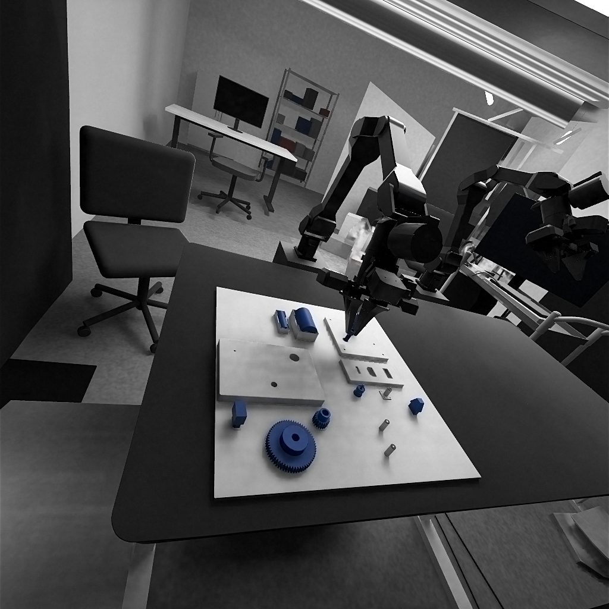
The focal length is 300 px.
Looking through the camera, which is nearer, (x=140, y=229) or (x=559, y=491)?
(x=559, y=491)

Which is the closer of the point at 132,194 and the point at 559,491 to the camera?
the point at 559,491

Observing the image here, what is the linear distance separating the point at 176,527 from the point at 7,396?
1297 millimetres

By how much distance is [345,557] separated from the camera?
3.556 ft

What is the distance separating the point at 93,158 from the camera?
1258 millimetres

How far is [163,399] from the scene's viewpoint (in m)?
0.358

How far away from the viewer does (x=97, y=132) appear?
1.223 metres

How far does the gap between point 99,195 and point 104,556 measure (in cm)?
144.1

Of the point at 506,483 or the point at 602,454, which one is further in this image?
the point at 602,454

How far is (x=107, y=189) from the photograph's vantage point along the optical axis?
4.451 ft

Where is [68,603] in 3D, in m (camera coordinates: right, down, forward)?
(-0.266, 0.337, 0.335)

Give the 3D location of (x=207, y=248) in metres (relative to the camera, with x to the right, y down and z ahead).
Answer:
(-0.235, -0.134, 0.717)

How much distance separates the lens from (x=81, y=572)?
0.357 metres

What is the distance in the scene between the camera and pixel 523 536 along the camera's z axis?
56.37 inches

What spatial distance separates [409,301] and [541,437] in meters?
0.394

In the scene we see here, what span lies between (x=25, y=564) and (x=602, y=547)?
2238 millimetres

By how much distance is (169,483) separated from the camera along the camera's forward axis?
289mm
